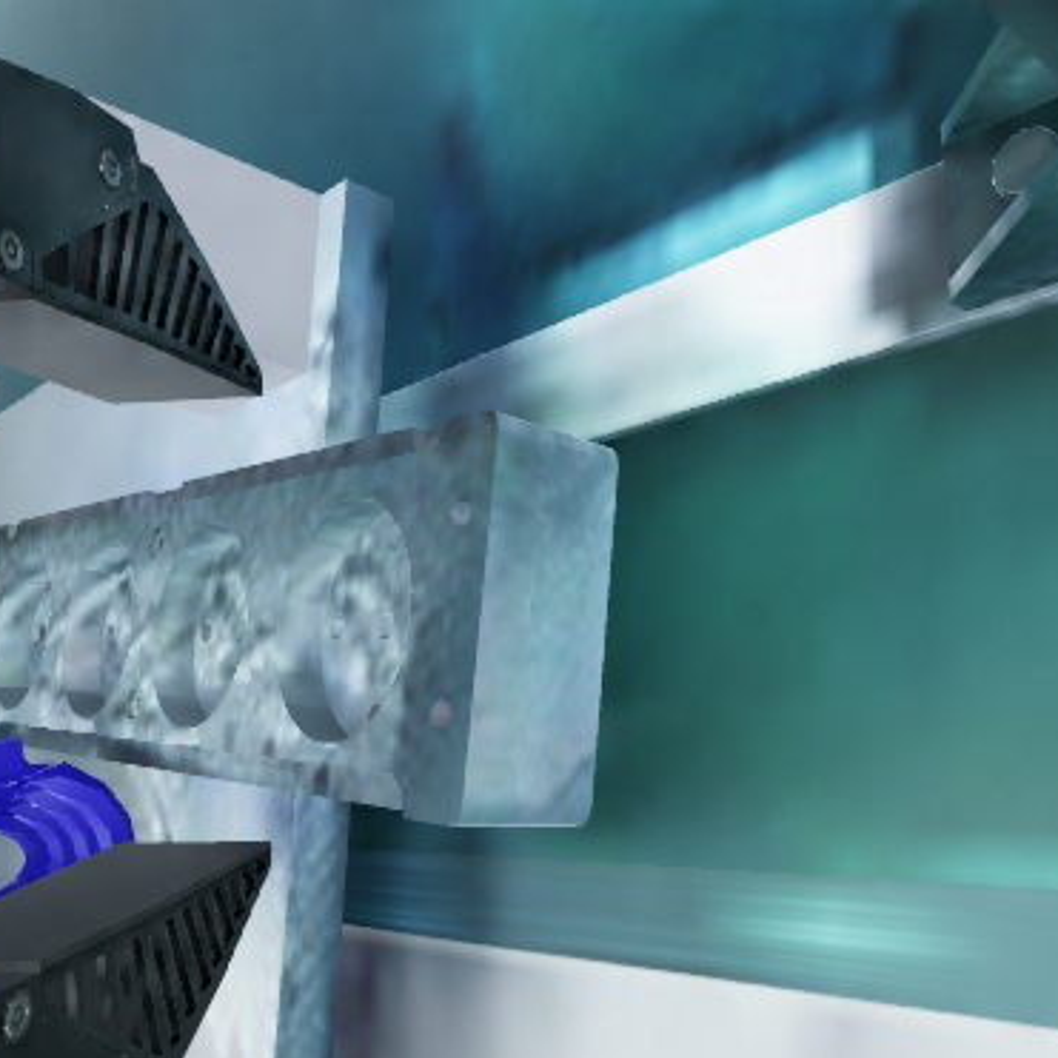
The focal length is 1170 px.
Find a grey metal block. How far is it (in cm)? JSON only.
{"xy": [437, 574], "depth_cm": 15.5}
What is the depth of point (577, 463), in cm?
16.1
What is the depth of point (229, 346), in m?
0.186
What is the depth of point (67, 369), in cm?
17.4
